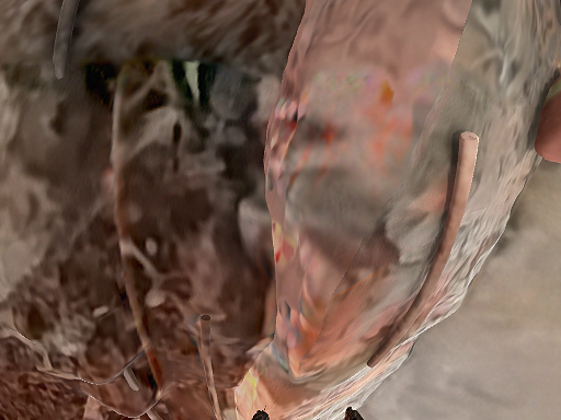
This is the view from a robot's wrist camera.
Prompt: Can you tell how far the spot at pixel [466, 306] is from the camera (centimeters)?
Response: about 18.6 centimeters

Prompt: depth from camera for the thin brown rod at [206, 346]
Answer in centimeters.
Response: about 14.2 centimeters

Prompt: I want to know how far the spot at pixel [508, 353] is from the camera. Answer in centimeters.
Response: about 14.2 centimeters

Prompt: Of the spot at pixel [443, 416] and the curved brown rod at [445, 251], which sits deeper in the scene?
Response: the spot at pixel [443, 416]

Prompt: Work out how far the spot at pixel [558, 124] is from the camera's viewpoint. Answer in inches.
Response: about 3.4 inches

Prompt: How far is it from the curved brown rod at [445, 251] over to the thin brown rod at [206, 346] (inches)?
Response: about 5.4 inches

